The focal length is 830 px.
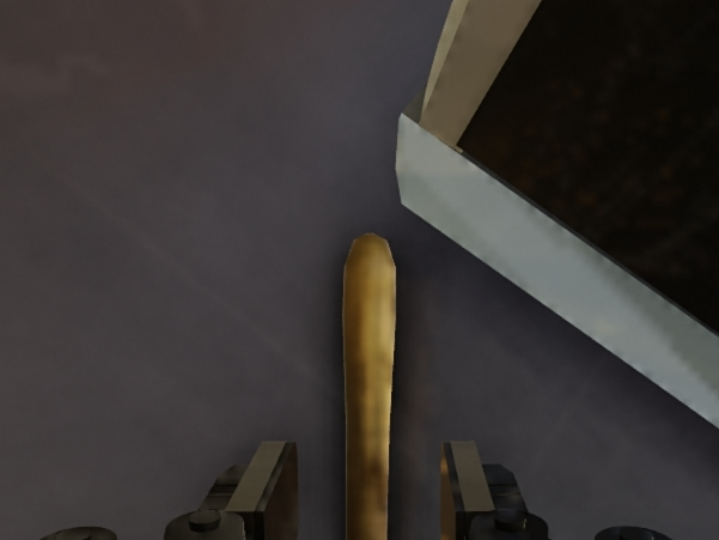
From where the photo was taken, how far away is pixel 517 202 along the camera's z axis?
0.552ft

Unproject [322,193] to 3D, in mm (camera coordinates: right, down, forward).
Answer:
(-10, -21, 228)

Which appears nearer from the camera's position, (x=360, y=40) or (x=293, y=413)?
(x=293, y=413)

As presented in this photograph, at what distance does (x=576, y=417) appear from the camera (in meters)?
0.214

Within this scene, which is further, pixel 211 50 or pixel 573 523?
pixel 211 50

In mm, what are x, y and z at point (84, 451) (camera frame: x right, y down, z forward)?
(-62, 41, 189)

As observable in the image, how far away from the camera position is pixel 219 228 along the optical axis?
8.60 inches

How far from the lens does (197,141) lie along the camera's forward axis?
0.748ft

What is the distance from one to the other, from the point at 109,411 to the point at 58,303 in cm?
3.0

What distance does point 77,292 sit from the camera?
0.205 meters

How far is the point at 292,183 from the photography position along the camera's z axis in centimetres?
22.8

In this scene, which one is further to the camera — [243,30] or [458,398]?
[243,30]

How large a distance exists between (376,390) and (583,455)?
2.30 inches

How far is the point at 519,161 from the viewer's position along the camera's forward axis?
0.157m

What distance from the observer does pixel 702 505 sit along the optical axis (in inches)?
8.24

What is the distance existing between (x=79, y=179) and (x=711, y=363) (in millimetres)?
158

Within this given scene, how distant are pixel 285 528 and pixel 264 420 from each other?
0.140 ft

